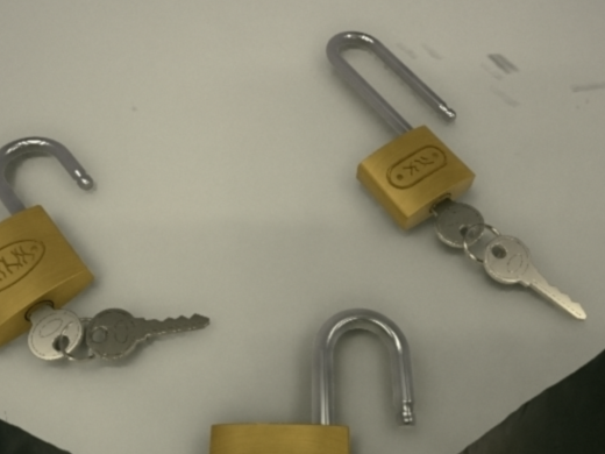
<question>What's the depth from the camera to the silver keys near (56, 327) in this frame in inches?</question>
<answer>7 inches</answer>
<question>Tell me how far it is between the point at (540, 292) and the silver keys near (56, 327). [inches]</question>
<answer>6 inches</answer>
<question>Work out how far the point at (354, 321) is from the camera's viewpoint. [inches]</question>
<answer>7 inches</answer>
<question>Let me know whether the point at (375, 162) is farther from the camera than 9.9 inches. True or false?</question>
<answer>false</answer>
